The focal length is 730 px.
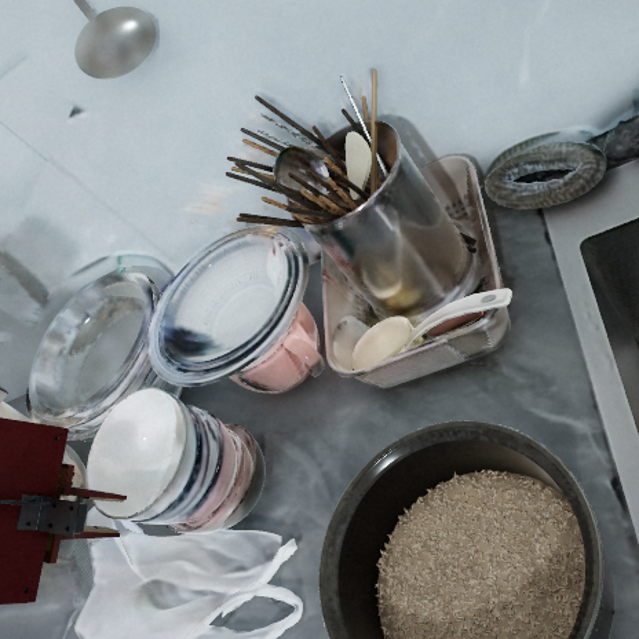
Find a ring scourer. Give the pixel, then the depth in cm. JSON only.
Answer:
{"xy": [543, 193], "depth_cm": 74.8}

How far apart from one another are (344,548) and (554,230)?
1.257 ft

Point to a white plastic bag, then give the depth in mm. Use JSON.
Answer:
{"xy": [167, 610], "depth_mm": 721}

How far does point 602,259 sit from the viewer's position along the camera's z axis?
744mm

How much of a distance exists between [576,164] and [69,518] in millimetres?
584

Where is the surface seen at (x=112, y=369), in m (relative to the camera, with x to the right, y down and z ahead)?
(-0.263, 0.064, 0.911)

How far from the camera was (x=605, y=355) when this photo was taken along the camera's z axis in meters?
0.646

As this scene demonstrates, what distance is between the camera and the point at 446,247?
73.0cm

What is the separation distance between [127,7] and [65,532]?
0.454m

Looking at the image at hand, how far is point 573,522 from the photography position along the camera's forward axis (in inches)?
21.45

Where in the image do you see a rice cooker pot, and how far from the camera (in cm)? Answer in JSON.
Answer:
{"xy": [471, 620], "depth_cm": 54.9}

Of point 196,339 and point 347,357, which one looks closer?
point 347,357

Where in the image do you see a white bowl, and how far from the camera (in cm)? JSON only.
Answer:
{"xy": [161, 441], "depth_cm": 74.8}

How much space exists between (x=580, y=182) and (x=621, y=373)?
202 mm

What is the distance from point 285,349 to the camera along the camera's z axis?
2.547 feet

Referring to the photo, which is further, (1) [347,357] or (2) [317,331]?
(2) [317,331]

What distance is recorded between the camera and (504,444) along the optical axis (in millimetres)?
542

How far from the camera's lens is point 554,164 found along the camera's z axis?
771mm

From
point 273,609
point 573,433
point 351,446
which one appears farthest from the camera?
point 351,446

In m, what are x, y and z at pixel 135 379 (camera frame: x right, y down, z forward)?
(-0.211, 0.069, 0.825)

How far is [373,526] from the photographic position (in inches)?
23.80
